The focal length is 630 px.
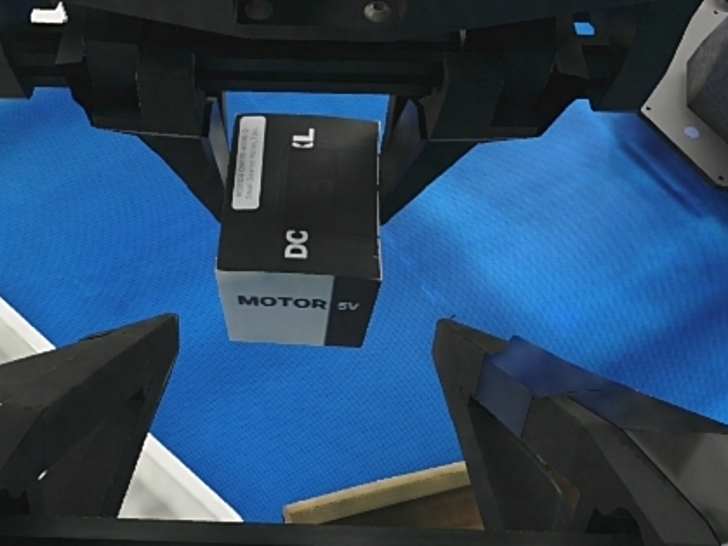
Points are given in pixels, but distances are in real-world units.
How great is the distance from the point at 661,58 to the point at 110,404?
0.13 m

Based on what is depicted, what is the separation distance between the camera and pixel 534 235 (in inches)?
20.32

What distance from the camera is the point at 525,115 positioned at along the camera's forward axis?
145 millimetres

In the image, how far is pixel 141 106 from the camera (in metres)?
0.13

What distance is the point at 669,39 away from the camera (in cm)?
13.4

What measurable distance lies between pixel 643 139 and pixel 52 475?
0.57 meters

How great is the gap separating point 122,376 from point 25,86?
0.07 metres

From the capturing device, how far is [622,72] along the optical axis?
0.456 ft

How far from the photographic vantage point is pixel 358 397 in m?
0.44

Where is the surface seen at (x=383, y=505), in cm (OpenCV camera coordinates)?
(1.1, 14.4, 39.6)

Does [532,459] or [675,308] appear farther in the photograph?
[675,308]

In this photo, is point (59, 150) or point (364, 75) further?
point (59, 150)

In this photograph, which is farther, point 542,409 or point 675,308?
point 675,308

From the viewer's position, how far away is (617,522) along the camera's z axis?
0.09m

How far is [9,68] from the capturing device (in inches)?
5.02

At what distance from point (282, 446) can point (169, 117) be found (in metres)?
0.32

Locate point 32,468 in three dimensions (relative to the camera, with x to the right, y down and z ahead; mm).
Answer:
(-46, 27, 84)

